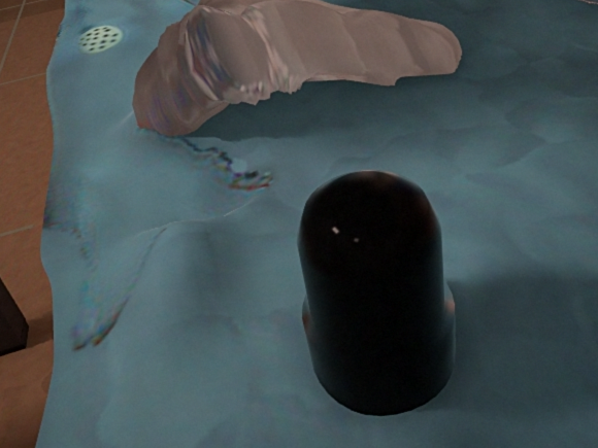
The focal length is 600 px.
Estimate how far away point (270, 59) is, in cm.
20.7
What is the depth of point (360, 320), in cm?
11.3
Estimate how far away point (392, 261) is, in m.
0.106
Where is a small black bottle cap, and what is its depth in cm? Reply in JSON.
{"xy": [383, 247], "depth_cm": 10.5}
